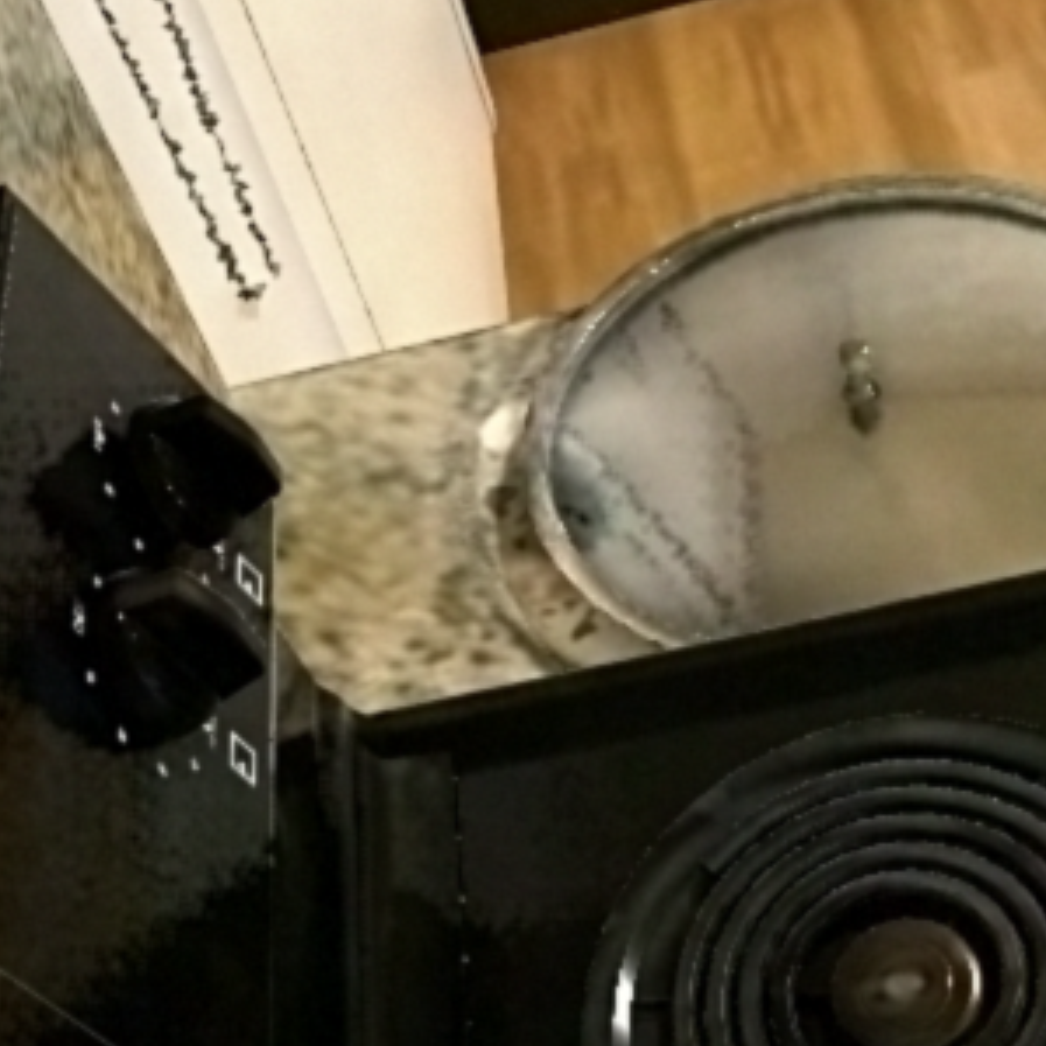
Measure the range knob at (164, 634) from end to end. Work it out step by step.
Physical size ~ 4.9 cm
Endpoints: (112, 573), (222, 702)
Size in pixels = sqrt((222 - 112)**2 + (702 - 573)**2) = 170 px
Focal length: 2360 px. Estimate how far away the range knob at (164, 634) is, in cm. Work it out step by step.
Distance from the camera = focal length * physical size / size in pixels = 2360 * 4.9 / 170 = 68.0 cm
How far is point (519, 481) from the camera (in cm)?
105.9
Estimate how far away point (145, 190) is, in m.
1.15
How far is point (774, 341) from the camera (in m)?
1.04
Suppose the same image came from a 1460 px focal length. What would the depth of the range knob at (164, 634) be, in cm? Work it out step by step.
Distance from the camera = focal length * physical size / size in pixels = 1460 * 4.9 / 170 = 42.1 cm
